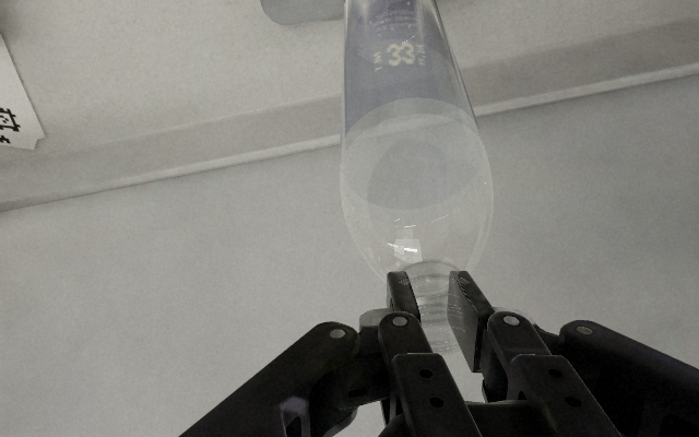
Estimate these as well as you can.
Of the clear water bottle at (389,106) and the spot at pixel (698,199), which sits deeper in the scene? spot at pixel (698,199)
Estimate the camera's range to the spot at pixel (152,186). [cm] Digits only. 58.1
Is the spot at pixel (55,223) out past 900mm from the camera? No
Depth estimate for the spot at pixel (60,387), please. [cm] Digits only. 39.0
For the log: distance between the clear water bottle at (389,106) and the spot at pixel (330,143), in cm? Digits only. 36.4
